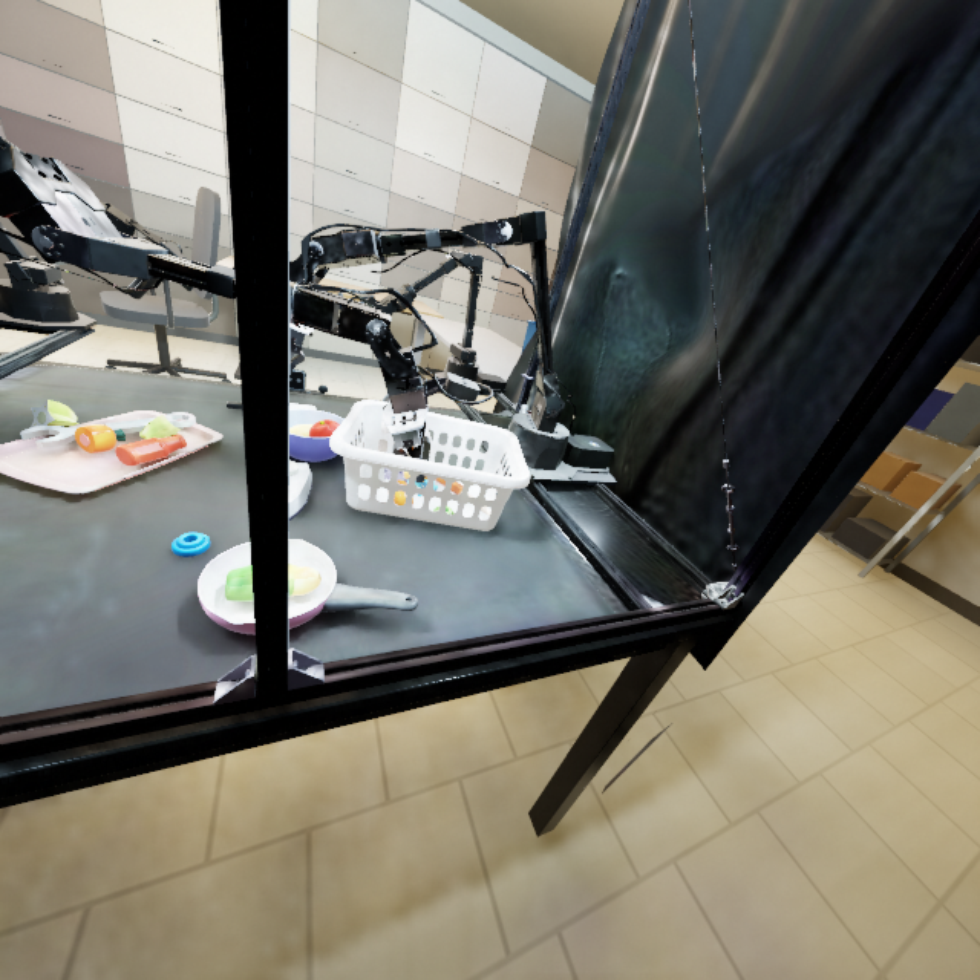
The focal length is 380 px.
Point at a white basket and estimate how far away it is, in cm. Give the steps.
Position in the image: (483, 487)
Opposite edges: (332, 449), (529, 482)
Size in the image = sqrt((529 - 332)**2 + (482 - 449)**2) = 200 px
Real size ~ 26.1 cm
Distance from the camera = focal length * real size / size in the image = 380 * 26.1 / 200 = 49.6 cm
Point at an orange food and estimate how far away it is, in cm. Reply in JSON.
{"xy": [84, 437], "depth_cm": 50.0}
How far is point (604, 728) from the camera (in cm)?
71.9
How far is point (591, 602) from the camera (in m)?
0.517
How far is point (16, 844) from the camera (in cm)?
70.5
